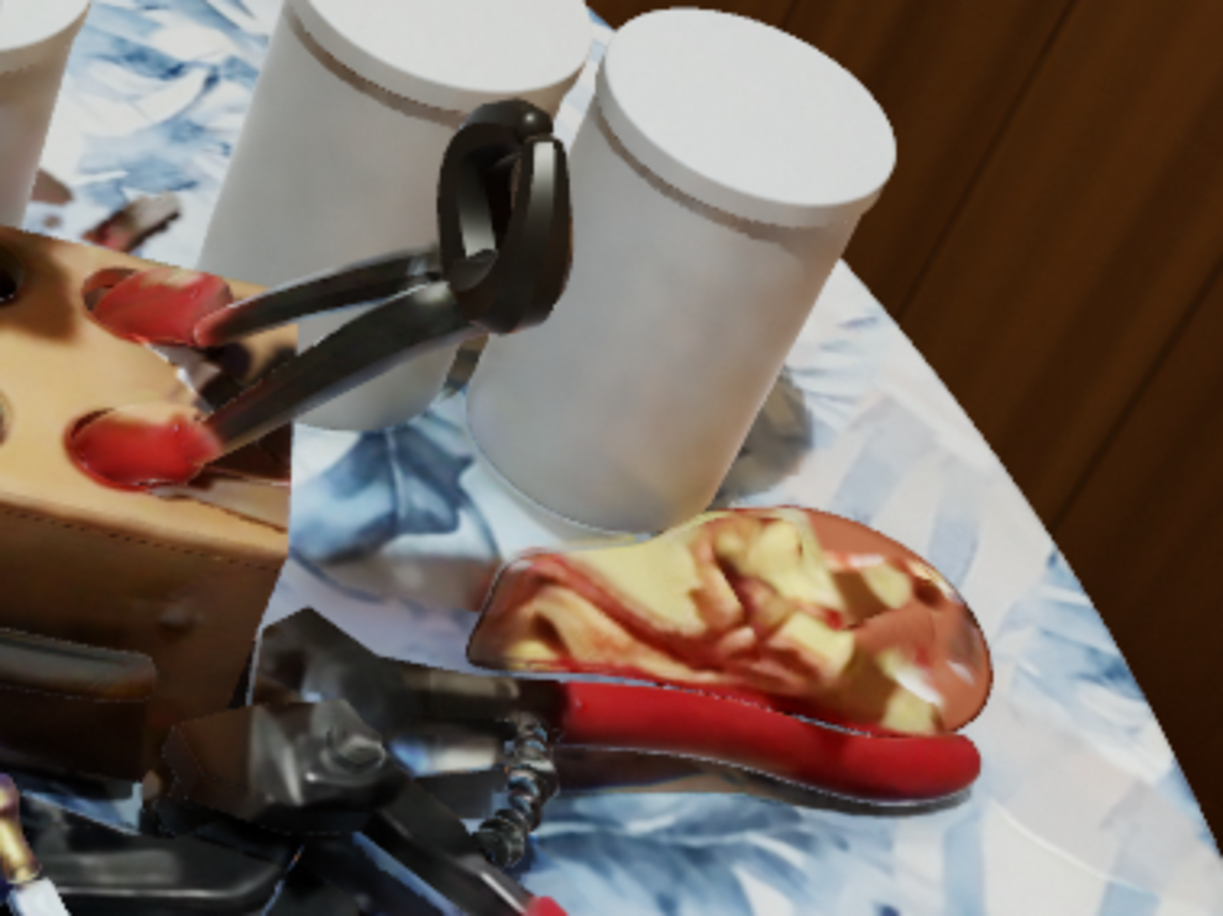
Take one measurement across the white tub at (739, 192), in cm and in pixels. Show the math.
Physical size ≈ 13.0 cm
Edge pixels: (550, 508), (785, 36)
Size in the image = √((785 - 550)² + (508 - 36)²) = 527 px
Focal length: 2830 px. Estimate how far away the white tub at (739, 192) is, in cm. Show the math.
Depth = focal length · physical size / size in the image = 2830 · 13.0 / 527 = 69.8 cm
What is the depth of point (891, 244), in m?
1.374
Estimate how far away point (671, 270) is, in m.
0.659
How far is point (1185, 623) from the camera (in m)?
1.362
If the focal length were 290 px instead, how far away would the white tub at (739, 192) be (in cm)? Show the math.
Depth = focal length · physical size / size in the image = 290 · 13.0 / 527 = 7.2 cm
